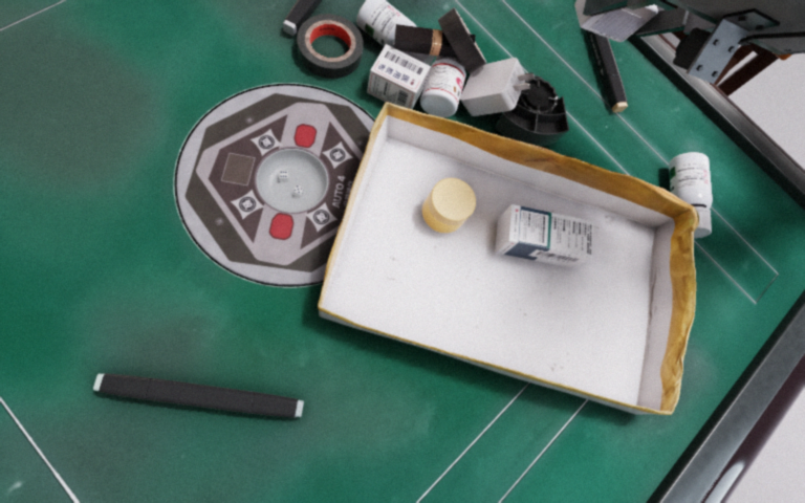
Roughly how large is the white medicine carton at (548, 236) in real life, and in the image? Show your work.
True span ≈ 8.3 cm
Edges: (496, 227), (592, 245)
Apparent span = √((592 - 496)² + (245 - 227)²) = 98 px
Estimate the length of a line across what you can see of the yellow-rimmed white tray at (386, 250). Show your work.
True span ≈ 31.7 cm
Edges: (347, 206), (694, 314)
Apparent span = √((694 - 347)² + (314 - 206)²) = 363 px
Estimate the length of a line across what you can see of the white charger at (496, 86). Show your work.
True span ≈ 6.4 cm
Edges: (470, 114), (518, 63)
Apparent span = √((518 - 470)² + (114 - 63)²) = 70 px
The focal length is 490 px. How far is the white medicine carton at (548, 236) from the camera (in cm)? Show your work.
Distance = focal length · true span / apparent span = 490 · 8.3 / 98 = 41.5 cm
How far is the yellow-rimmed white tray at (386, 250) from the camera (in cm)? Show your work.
Distance = focal length · true span / apparent span = 490 · 31.7 / 363 = 42.8 cm
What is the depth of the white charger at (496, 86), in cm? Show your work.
Distance = focal length · true span / apparent span = 490 · 6.4 / 70 = 44.8 cm
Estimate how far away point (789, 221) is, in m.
0.52
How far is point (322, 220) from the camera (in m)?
0.43
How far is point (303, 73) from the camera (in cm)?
47.2
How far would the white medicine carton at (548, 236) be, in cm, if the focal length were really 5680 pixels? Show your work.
Distance = focal length · true span / apparent span = 5680 · 8.3 / 98 = 481.1 cm
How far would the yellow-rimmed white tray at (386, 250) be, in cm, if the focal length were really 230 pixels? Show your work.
Distance = focal length · true span / apparent span = 230 · 31.7 / 363 = 20.1 cm
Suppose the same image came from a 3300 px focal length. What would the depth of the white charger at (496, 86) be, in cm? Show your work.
Distance = focal length · true span / apparent span = 3300 · 6.4 / 70 = 301.7 cm
